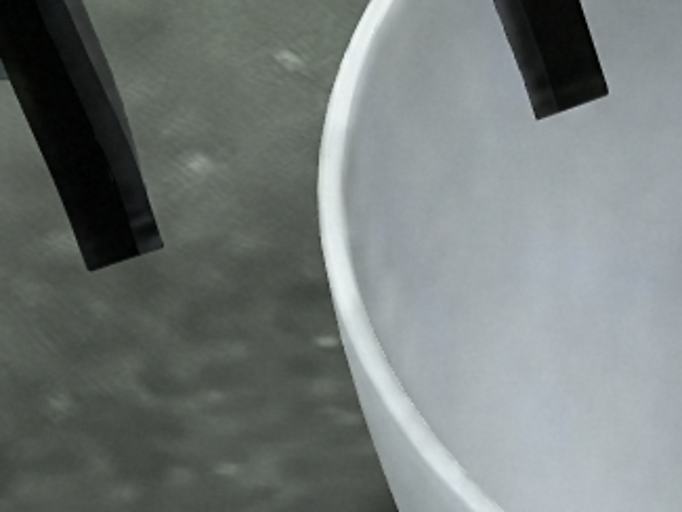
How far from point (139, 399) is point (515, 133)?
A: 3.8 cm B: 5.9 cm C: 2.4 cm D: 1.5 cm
B
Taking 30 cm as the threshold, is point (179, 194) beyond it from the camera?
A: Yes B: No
A
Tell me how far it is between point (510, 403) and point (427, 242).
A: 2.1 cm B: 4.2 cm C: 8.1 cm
A
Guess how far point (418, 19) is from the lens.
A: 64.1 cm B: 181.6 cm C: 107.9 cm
A
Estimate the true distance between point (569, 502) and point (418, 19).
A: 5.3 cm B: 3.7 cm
A
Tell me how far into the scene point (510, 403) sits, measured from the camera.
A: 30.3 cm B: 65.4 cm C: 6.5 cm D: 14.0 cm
B
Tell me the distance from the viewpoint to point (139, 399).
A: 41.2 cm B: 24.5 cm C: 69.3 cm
C
